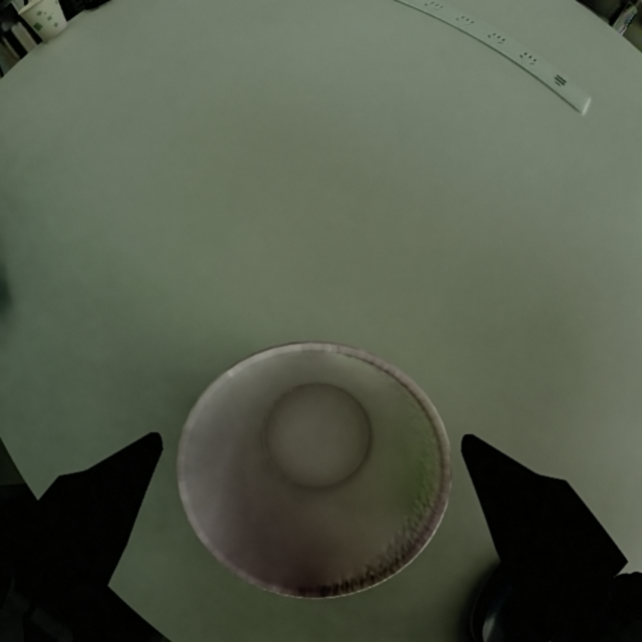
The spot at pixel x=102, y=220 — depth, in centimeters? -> In this image, the depth of the spot at pixel x=102, y=220 is roughly 18.4 centimeters.
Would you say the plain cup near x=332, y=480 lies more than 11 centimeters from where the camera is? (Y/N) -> Y
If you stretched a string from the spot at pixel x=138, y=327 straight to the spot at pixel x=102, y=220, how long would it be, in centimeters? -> Going straight from the spot at pixel x=138, y=327 to the spot at pixel x=102, y=220 covers 8.7 centimeters.
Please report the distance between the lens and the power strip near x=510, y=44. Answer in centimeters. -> From the viewpoint of this photo, the power strip near x=510, y=44 is 22.9 centimeters away.
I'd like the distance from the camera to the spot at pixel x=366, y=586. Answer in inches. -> In this image, the depth of the spot at pixel x=366, y=586 is roughly 2.7 inches.
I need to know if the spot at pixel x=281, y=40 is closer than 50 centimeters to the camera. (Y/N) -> Y
